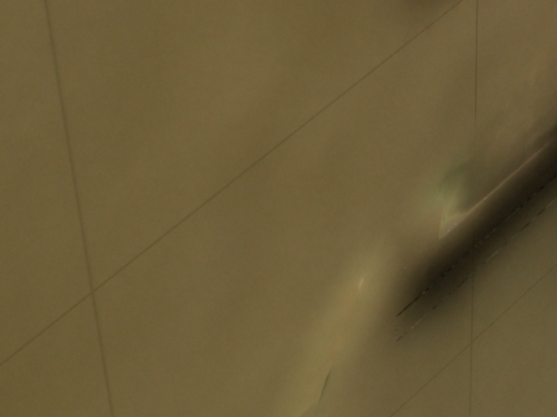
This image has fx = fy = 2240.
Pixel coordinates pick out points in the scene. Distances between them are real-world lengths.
point (x=388, y=46) to point (x=75, y=94) straight line	1.6 feet
point (x=537, y=407) distance from viewpoint	10.5 feet
farther-by point (x=388, y=46) vs point (x=75, y=94)	1.2 feet
point (x=301, y=278) camera depth	8.2 feet
